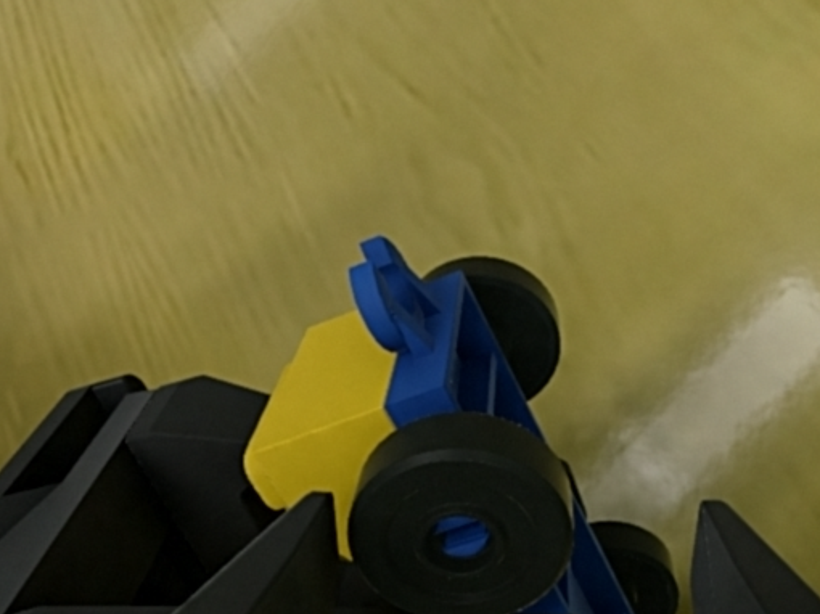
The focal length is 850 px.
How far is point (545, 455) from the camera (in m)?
0.103
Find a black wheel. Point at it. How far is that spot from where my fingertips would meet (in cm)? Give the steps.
Where the fingertips would meet: pixel (516, 534), depth ≈ 10.7 cm
Black wheel: pixel (393, 550), depth ≈ 10.3 cm
Forward = object depth - fingertip depth = 10.3 - 10.7 = -0.4 cm
Right of the fingertips ≈ -1.5 cm
Down from the fingertips ≈ 0.0 cm
Distance = √(forward² + right² + down²) = √((-0.4)² + (-1.5)² + 0.0²) = 1.6 cm
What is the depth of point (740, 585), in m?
0.085
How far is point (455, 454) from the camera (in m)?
0.097
